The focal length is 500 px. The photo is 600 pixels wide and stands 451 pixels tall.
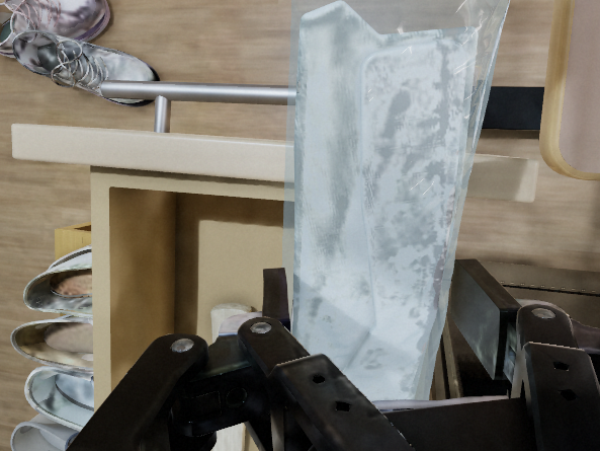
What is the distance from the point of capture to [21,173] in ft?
4.01

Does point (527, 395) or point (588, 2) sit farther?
point (588, 2)

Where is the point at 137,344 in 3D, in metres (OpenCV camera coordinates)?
(-0.099, 0.072, 0.305)

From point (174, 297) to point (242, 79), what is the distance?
801 mm

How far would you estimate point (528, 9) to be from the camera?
3.033ft

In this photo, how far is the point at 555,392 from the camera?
0.09 m

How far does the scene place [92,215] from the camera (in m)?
0.27

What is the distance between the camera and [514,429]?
0.294ft

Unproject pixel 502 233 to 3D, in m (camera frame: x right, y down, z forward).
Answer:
(0.397, 0.016, 0.993)

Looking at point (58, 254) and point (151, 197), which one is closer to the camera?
point (151, 197)

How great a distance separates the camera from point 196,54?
3.538ft

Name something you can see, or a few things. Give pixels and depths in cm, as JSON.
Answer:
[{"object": "sneaker", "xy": [66, 19], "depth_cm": 106.5}]

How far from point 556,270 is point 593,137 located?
2.521ft

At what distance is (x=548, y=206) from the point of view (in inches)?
38.04

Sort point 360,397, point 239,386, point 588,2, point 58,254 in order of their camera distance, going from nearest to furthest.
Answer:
point 360,397
point 239,386
point 588,2
point 58,254

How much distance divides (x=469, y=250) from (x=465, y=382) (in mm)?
610

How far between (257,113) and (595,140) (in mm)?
883

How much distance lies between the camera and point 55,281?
685mm
